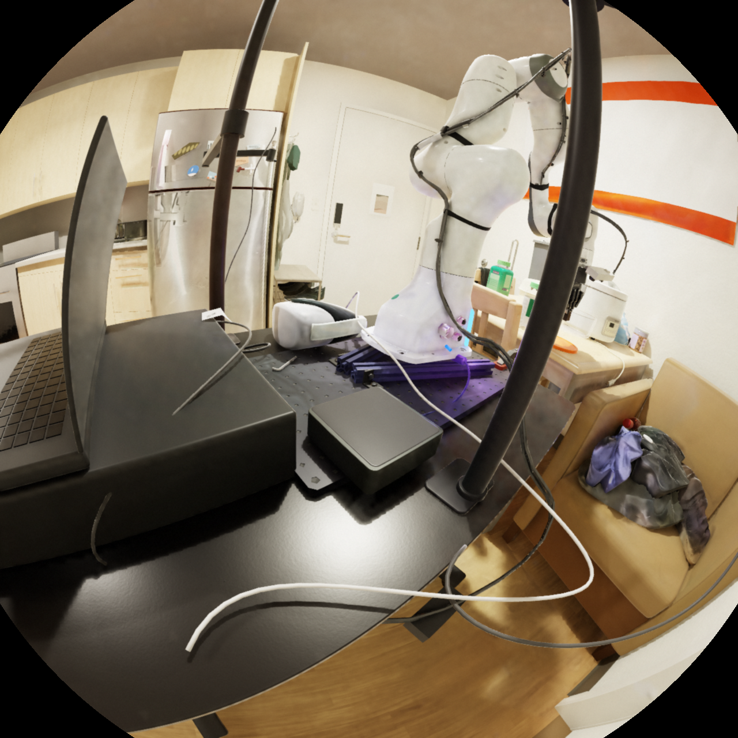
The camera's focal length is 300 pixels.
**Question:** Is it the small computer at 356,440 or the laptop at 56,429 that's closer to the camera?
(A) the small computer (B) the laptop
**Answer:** (B) the laptop

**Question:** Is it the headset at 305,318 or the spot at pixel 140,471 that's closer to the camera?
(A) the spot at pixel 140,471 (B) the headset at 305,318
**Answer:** (A) the spot at pixel 140,471

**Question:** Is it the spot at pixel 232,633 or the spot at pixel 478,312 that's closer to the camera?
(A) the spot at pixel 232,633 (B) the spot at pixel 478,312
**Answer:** (A) the spot at pixel 232,633

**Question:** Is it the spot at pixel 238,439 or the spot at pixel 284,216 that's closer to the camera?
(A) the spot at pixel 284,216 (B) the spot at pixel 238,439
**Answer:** (B) the spot at pixel 238,439

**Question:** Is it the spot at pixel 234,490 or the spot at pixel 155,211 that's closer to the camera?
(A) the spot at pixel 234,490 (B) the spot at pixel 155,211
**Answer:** (A) the spot at pixel 234,490

